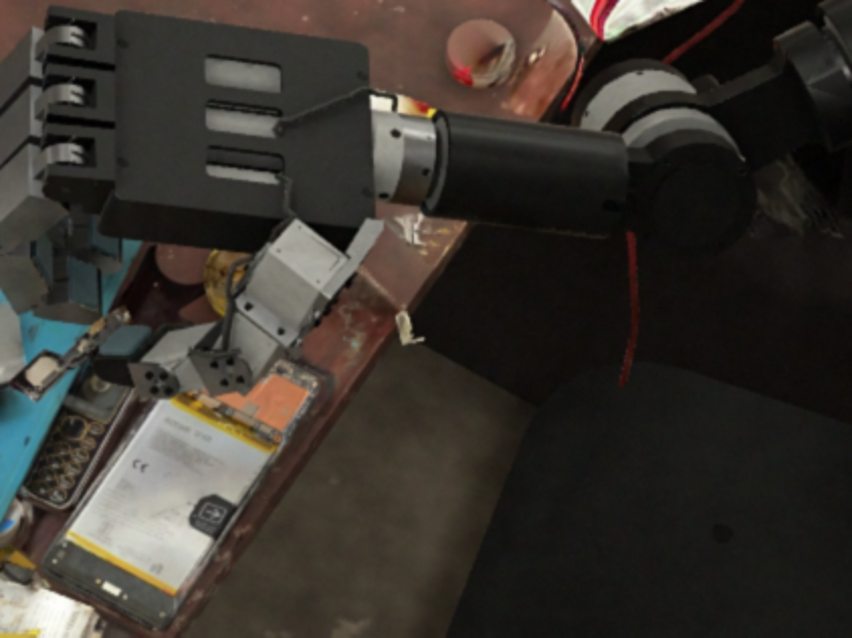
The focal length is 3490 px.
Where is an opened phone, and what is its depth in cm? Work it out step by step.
Position in the image: (126, 511)
Edges: (123, 438), (242, 517)
Size in pixels = sqrt((242 - 123)^2 + (517 - 438)^2) = 143 px
Real size ≈ 7.5 cm
Depth = focal length * real size / size in pixels = 3490 * 7.5 / 143 = 183.0 cm
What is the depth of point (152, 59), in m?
1.575
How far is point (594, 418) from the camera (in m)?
2.184
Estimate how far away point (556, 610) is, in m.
2.116
